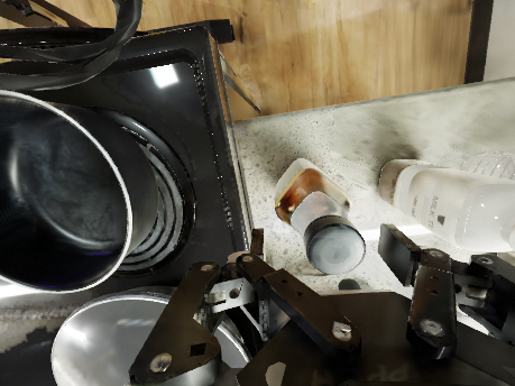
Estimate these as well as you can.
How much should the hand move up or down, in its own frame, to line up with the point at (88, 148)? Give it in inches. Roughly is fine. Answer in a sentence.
The gripper's vertical error to the point at (88, 148), expressed in its own frame, is 2 inches up.

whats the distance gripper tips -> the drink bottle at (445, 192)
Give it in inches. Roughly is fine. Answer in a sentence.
The gap from the gripper tips to the drink bottle at (445, 192) is around 5 inches.

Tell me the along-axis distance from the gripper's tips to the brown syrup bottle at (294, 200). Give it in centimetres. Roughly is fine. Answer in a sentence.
Along the gripper's pointing direction, the brown syrup bottle at (294, 200) lies ahead of the fingertips by 6 centimetres.

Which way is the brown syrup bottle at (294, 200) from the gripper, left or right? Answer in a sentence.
The brown syrup bottle at (294, 200) lies to the gripper's left.

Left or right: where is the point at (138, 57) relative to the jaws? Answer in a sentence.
To line up with the point at (138, 57), the gripper must shift left.

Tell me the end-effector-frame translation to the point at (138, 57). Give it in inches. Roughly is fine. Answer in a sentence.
The hand-frame displacement from the fingertips to the point at (138, 57) is 7 inches to the left, 5 inches up and 6 inches forward.

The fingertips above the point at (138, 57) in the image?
Nope.

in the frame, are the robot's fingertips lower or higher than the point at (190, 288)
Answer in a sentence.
In the frame, the robot's fingertips appear higher than the point at (190, 288).

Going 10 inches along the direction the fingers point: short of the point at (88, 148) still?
nope

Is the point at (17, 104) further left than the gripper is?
yep

